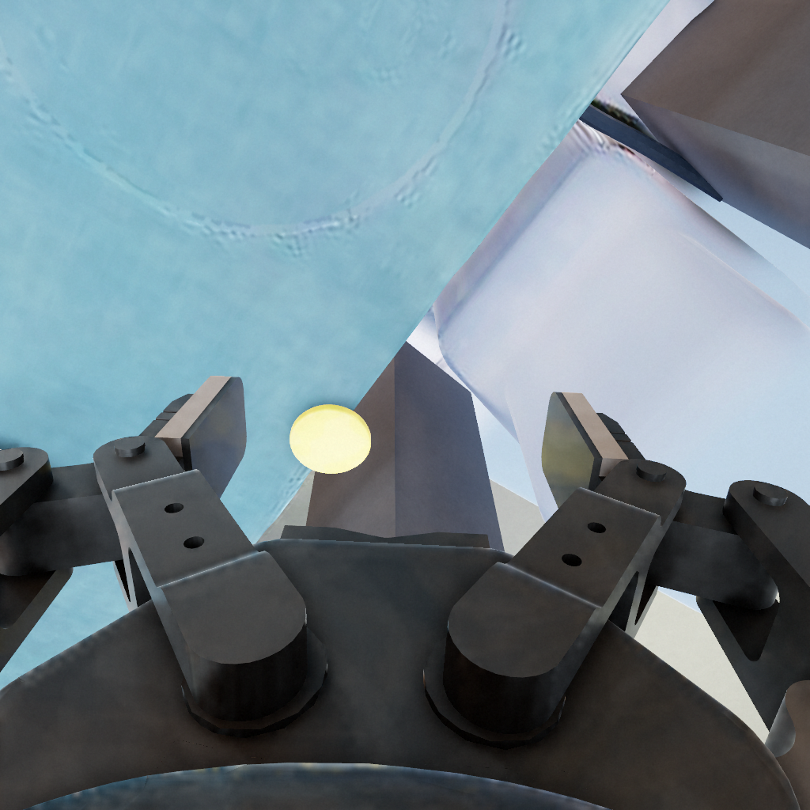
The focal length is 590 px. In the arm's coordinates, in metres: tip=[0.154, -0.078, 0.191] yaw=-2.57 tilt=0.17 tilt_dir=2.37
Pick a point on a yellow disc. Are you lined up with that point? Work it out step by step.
Yellow disc: pixel (345, 439)
Where the gripper would land: (394, 226)
Error right in the image ≈ -0.025 m
Error up in the image ≈ -0.126 m
Image right, in the arm's axes = (cos(yaw), sin(yaw)) = (cos(-2.57), sin(-2.57)) = (-0.841, -0.541)
Image up, in the arm's axes = (-sin(yaw), cos(yaw)) = (0.541, -0.841)
Move = error right · image right + error up · image up = -0.025 · (-0.841, -0.541) + (-0.126) · (0.541, -0.841) = (-0.047, 0.119) m
Target = tip + move = (0.154, -0.078) + (-0.047, 0.119) = (0.107, 0.041) m
Distance to move = √((-0.047)² + 0.119²) = 0.128 m
Lined up (within 0.02 m)? 0.128 ≥ 0.02, so no
